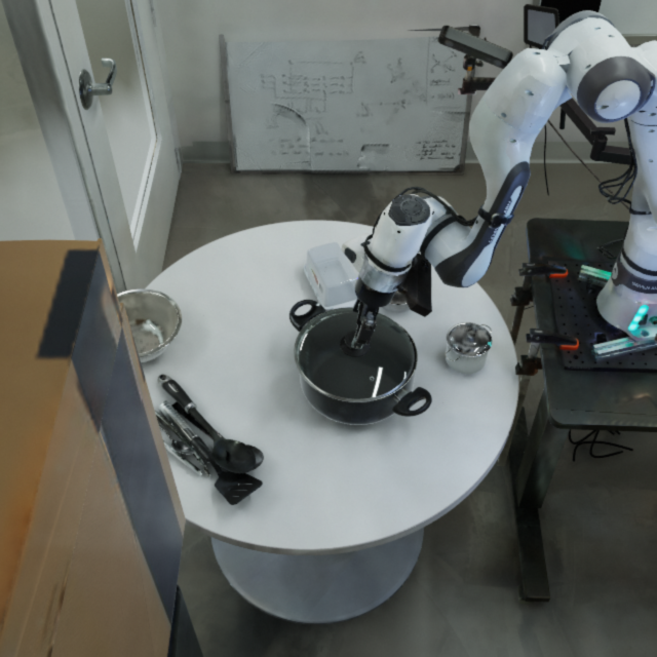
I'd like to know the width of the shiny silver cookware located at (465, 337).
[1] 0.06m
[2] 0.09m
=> [2] 0.09m
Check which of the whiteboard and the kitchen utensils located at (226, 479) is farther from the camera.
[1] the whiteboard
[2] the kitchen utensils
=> [1] the whiteboard
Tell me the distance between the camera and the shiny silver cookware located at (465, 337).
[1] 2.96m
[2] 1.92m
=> [2] 1.92m
